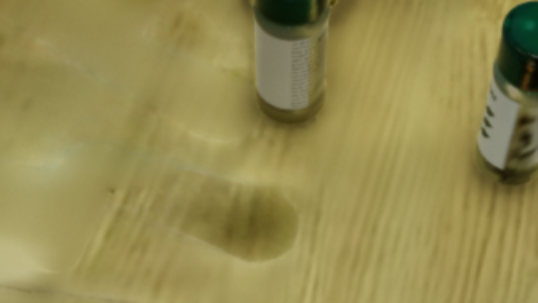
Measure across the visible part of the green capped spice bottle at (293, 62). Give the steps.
True size: about 3.3 cm
Opposite edges: (256, 61), (326, 64)
Size in pixels = sqrt((326 - 256)^2 + (64 - 61)^2) = 70 px
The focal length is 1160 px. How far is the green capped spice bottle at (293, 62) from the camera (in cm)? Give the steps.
Distance from the camera = focal length * true size / size in pixels = 1160 * 3.3 / 70 = 54.7 cm
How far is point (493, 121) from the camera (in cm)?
53.6
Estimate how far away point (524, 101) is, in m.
0.513
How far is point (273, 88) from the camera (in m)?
0.557
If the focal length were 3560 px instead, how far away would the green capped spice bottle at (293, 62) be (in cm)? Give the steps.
Distance from the camera = focal length * true size / size in pixels = 3560 * 3.3 / 70 = 167.8 cm
